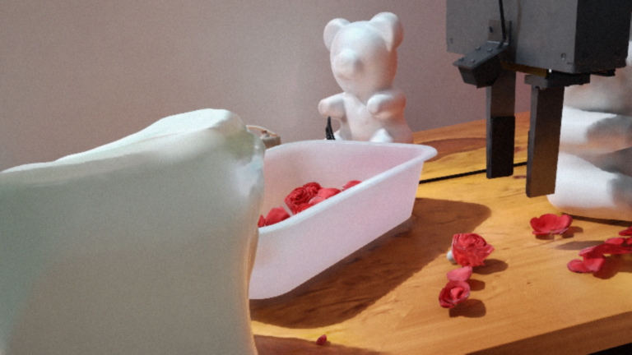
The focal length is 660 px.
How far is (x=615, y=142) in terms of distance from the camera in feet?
1.856

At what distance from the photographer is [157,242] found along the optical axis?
336 millimetres

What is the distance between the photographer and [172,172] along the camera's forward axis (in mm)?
343

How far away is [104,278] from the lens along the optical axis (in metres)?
0.333

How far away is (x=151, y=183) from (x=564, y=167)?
16.69 inches

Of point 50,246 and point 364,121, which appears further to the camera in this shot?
point 364,121

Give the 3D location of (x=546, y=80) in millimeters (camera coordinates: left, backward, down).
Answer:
(-161, -458, -67)

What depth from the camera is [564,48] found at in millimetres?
431

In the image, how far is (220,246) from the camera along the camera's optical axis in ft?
1.173

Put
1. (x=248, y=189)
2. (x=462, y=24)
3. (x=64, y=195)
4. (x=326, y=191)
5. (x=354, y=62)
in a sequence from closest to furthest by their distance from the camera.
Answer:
(x=64, y=195), (x=248, y=189), (x=462, y=24), (x=326, y=191), (x=354, y=62)

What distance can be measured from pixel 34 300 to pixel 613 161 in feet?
1.616

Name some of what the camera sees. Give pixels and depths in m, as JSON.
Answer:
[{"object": "red rose", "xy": [476, 247], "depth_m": 0.529}, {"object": "loose red roses", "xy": [588, 264], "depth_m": 0.500}, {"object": "red petals", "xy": [543, 228], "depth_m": 0.596}, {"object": "black power cord", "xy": [448, 177], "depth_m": 0.805}, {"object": "white bear figurine", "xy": [374, 71], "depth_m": 0.906}]

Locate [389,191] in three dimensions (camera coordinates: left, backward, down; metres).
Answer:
(-0.070, -0.624, 0.014)

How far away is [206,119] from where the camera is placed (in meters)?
0.409

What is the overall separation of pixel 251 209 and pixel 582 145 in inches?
13.87

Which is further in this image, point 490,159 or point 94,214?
point 490,159

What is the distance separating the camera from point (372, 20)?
917 millimetres

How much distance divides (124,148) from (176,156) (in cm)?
6.5
